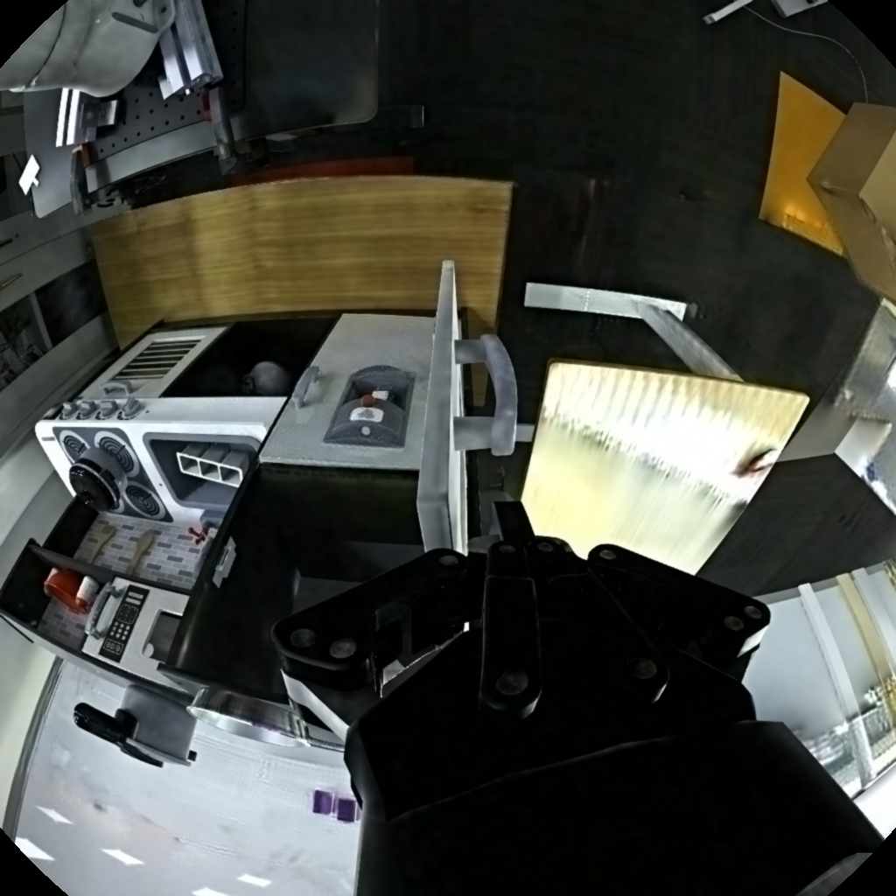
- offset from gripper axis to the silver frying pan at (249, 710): Left: 18.6 centimetres / down: 20.5 centimetres
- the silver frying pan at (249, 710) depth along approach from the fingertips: 4.5 centimetres
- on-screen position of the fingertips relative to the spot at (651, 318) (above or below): Below
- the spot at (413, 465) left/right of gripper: Left
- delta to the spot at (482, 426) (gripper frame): Left: 0.8 centimetres / up: 3.7 centimetres / forward: 1.6 centimetres
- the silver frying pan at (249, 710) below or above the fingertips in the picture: Below
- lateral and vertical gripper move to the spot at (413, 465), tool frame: Left: 6.3 centimetres / down: 8.3 centimetres
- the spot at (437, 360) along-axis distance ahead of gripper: 3.2 centimetres
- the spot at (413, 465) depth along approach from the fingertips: 33.8 centimetres
